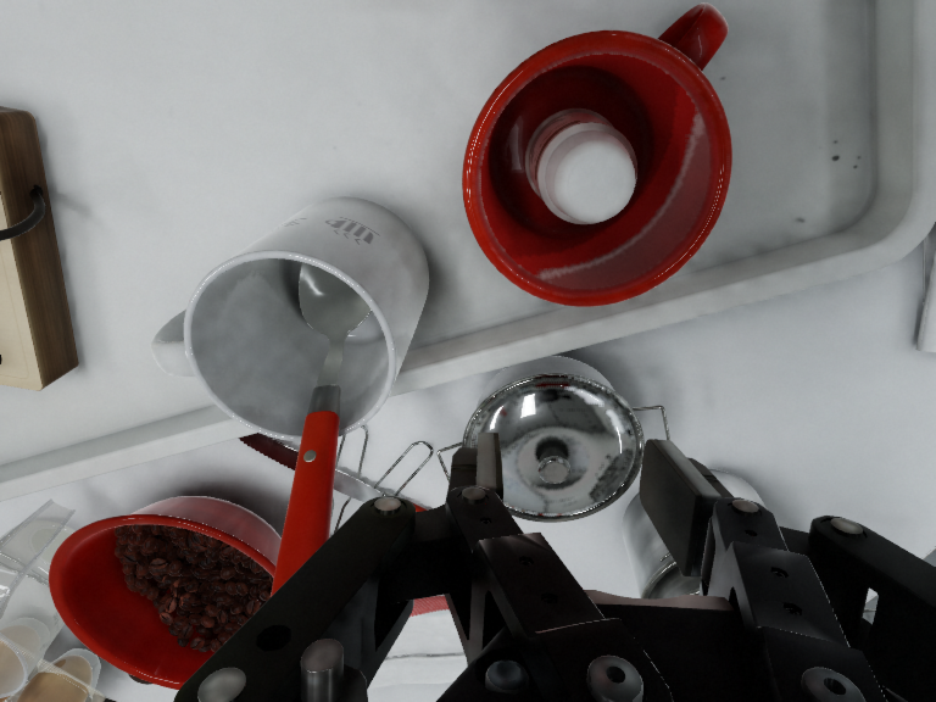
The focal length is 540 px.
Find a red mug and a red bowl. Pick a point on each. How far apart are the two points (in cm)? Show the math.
Red mug: at (653, 85), depth ~ 20.2 cm
Red bowl: at (139, 652), depth ~ 37.5 cm
Difference in the image plane ~ 43.3 cm
Depth difference = 37.5 - 20.2 = 17.3 cm
Straight-line distance = sqrt(difference in the image plane**2 + depth difference**2) = sqrt(43.3**2 + 17.3**2) = 46.6 cm
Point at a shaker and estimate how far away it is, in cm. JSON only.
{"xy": [605, 172], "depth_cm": 18.9}
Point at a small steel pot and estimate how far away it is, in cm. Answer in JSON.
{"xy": [553, 362], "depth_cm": 29.6}
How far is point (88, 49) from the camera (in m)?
0.247
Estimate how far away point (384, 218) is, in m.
0.257
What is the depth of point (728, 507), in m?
0.120
